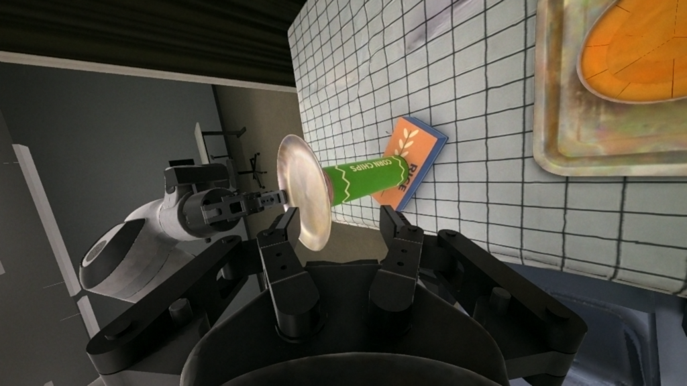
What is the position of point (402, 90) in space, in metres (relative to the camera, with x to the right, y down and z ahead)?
(0.129, -0.226, 0.440)

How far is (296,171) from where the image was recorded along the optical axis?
0.253 m

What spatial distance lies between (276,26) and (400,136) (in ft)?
2.765

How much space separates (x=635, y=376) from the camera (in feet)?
0.915

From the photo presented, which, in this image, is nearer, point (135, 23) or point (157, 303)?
point (157, 303)

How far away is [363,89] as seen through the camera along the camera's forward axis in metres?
0.514

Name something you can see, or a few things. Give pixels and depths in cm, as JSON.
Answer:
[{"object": "green chips can", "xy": [349, 187], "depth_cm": 31.5}, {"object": "round plate", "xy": [310, 190], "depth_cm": 23.0}]

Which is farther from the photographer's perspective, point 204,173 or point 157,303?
point 204,173

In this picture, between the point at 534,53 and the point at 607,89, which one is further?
the point at 534,53

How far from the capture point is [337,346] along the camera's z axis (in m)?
0.052

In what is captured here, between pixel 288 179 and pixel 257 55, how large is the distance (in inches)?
35.29

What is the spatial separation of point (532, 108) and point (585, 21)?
0.325ft

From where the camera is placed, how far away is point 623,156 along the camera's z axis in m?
0.239

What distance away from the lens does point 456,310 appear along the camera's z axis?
0.062 meters

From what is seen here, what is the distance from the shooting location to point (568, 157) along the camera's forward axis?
0.273 m

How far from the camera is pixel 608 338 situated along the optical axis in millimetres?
328

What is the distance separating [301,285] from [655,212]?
16.33 inches

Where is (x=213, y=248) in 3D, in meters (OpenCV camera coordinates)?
(-0.061, 0.026, 0.094)
